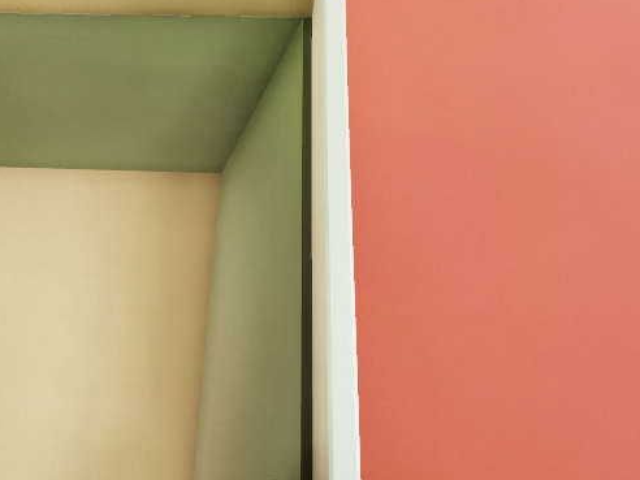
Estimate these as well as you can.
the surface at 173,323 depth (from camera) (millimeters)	138
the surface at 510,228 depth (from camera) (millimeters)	172
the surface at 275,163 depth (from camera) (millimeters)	118
